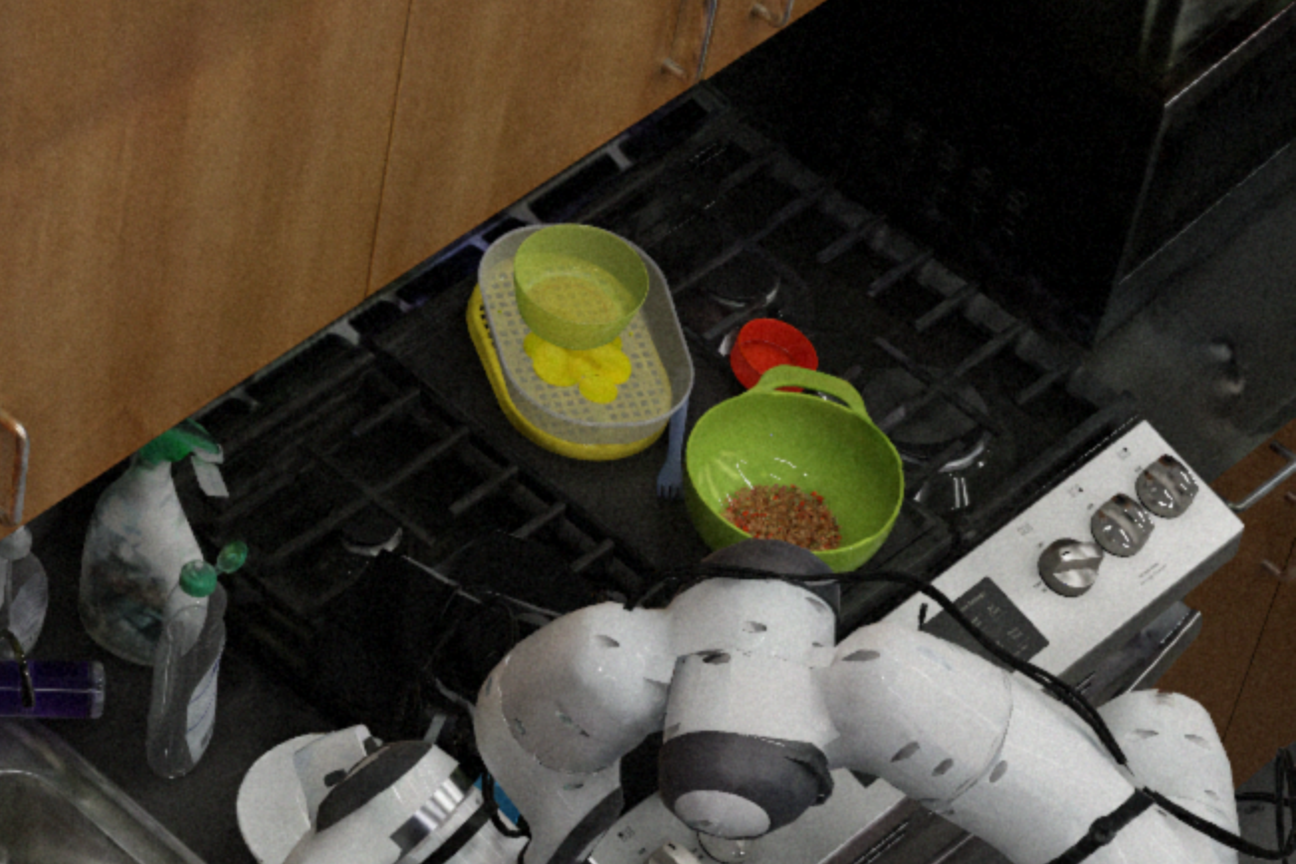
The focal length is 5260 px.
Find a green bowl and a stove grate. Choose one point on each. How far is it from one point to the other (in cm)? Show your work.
Green bowl: pixel (797, 444), depth ≈ 450.3 cm
Stove grate: pixel (1052, 367), depth ≈ 466.2 cm
Offset in the image plane ≈ 25.4 cm
Depth offset = 466.2 - 450.3 = 15.9 cm
Distance = sqrt(offset in the image plane^2 + depth offset^2) = sqrt(25.4^2 + 15.9^2) = 30.0 cm
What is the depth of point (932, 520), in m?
4.500
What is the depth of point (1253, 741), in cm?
544.7
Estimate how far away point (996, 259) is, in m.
4.799
